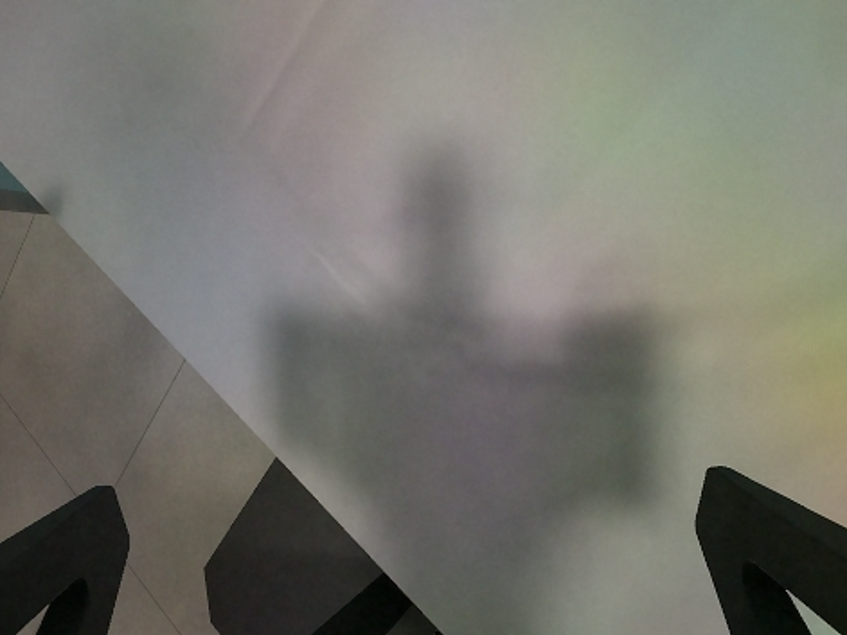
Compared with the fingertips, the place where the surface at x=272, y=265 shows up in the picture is higher.
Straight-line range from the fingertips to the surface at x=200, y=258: 245 millimetres.
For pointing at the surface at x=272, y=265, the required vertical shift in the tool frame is down.
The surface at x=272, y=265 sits 210 millimetres from the gripper's fingertips.
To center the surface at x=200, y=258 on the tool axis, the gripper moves 101 millimetres left and 46 millimetres down.
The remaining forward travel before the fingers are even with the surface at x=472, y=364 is 138 millimetres.
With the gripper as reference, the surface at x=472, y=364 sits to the right.
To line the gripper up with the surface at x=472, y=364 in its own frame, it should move 30 millimetres right and 58 millimetres down.
